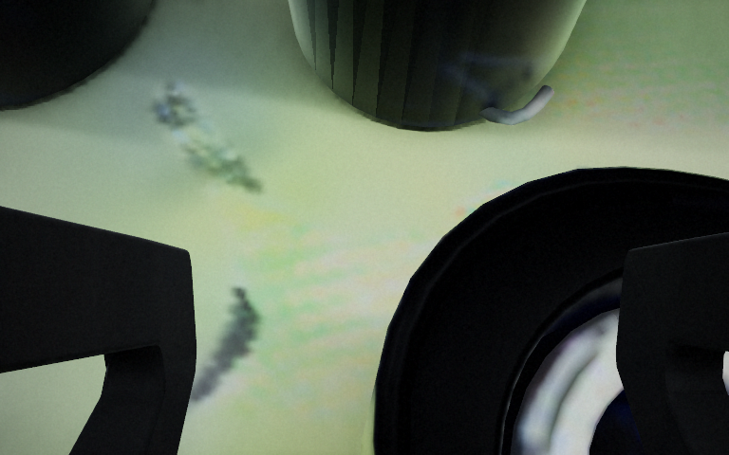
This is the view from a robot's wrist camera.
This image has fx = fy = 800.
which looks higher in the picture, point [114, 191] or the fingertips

Point [114, 191].

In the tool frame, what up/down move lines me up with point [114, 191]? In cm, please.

2.2 down

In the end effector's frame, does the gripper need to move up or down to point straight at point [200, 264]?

down

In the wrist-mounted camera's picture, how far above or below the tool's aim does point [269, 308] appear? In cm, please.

5.1 down

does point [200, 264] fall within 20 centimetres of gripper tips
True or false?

True.

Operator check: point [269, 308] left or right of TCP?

left

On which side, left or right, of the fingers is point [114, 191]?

left

